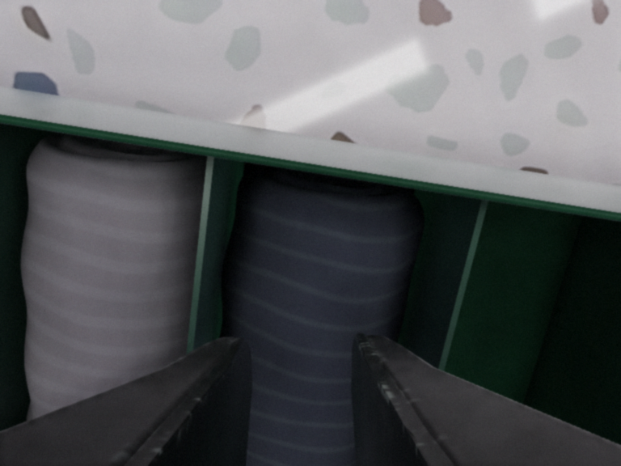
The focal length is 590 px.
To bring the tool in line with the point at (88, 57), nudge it left.
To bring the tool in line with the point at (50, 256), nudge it left.
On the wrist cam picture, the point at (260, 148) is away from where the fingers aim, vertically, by 52mm up.
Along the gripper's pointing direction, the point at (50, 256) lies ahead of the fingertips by 49mm.
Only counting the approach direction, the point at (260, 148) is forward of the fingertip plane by 25mm.
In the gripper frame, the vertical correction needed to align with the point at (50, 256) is 27mm up.
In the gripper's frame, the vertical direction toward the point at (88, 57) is up.
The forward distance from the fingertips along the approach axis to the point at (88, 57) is 92mm.
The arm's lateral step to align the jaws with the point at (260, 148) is 9mm to the left.
